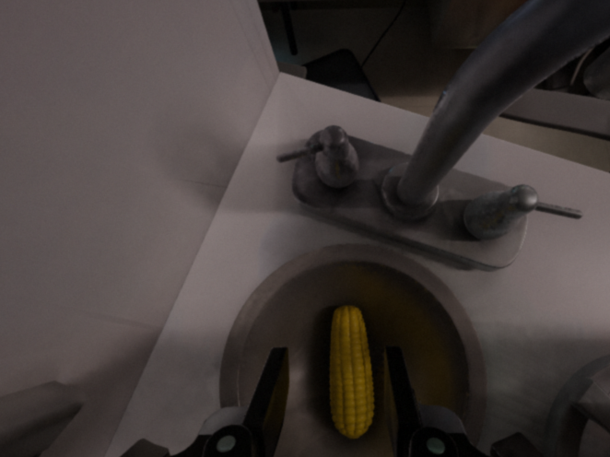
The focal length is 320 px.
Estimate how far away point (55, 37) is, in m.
0.094
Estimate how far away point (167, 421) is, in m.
0.192
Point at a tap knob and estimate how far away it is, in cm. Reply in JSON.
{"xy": [330, 166], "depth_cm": 18.0}
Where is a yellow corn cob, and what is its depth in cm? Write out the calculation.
Location: (350, 418)
Edge pixels: (329, 372), (372, 372)
Size in pixels = 372 − 329 = 43 px
True size ≈ 3.0 cm
Distance = focal length × true size / size in pixels = 320 × 3.0 / 43 = 22.3 cm
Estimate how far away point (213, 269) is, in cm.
21.3
